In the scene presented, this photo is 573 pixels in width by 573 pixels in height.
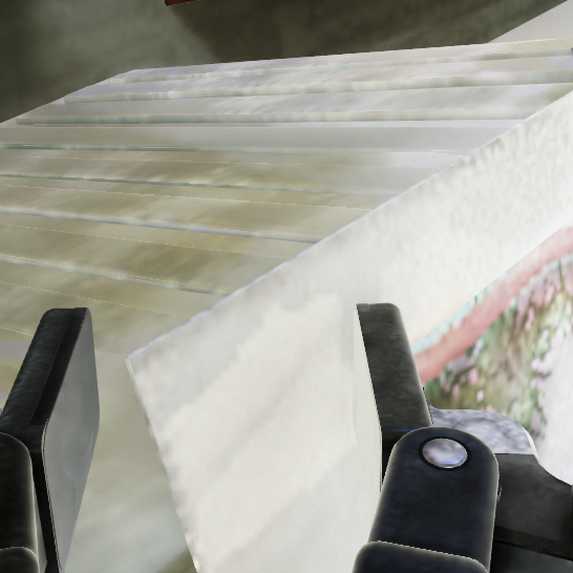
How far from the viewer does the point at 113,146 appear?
45.2 cm

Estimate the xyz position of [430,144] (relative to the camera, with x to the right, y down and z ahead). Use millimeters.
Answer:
(48, -47, 336)

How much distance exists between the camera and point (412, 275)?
185 millimetres

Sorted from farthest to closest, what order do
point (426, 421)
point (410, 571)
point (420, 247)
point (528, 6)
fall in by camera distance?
point (528, 6) > point (420, 247) > point (426, 421) > point (410, 571)

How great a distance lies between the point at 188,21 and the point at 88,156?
406 millimetres

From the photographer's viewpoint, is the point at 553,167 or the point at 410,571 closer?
the point at 410,571

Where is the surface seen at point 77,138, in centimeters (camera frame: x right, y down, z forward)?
(-9.9, -7.1, 48.3)

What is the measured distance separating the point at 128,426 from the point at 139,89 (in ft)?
1.171

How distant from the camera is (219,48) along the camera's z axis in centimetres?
85.2

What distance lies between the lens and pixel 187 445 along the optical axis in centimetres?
15.1

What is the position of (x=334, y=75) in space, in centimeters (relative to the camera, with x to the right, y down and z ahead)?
(2.1, -9.4, 45.1)

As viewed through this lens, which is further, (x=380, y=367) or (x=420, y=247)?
(x=420, y=247)

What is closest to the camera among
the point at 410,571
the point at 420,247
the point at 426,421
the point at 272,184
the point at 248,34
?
the point at 410,571

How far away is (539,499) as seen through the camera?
0.117 m

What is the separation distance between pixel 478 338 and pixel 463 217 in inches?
0.95

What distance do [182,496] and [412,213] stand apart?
66mm

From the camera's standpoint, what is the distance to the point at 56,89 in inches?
29.39

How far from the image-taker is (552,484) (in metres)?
0.120

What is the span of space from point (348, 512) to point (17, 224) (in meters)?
0.240

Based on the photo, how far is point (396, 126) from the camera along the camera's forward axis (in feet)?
1.218

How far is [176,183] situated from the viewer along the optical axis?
14.74 inches

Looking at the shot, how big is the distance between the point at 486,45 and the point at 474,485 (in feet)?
1.165

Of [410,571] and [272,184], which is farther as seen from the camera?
[272,184]
